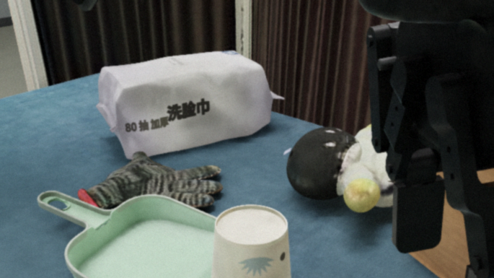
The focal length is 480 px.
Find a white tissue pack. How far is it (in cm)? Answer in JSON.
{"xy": [173, 109], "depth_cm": 61.5}
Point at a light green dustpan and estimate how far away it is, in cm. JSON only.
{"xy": [137, 261], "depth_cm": 44.2}
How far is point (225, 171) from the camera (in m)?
0.596
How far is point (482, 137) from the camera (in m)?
0.148
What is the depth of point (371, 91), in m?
0.231
